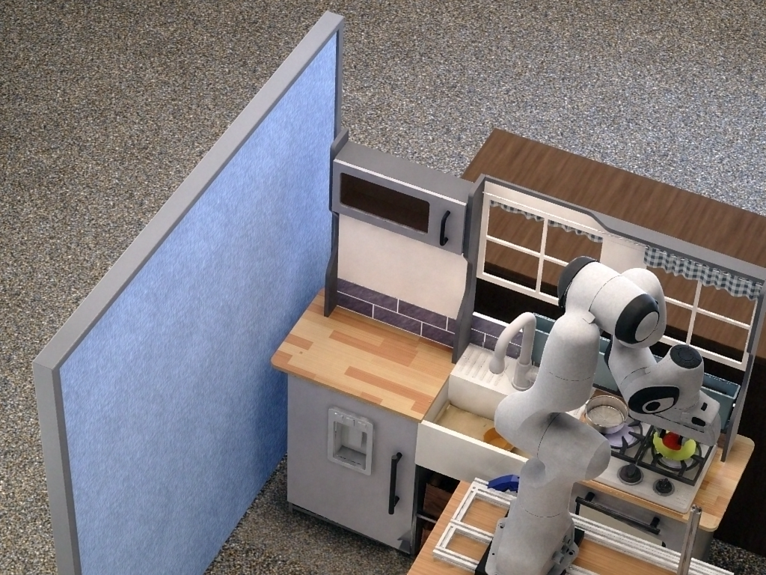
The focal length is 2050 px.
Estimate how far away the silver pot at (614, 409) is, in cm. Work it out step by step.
Real span ≈ 9.7 cm
Opposite edges: (585, 414), (628, 414)
Apparent span = 628 - 585 = 43 px
Depth = focal length * real span / apparent span = 2050 * 9.7 / 43 = 462.4 cm
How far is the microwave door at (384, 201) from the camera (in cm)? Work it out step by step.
Real span ≈ 32.1 cm
Opposite edges: (332, 184), (464, 229)
Apparent span = sqrt((464 - 332)^2 + (229 - 184)^2) = 139 px
Depth = focal length * real span / apparent span = 2050 * 32.1 / 139 = 473.4 cm
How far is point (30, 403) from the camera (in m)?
5.373
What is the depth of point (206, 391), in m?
4.559
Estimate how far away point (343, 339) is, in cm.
484.2
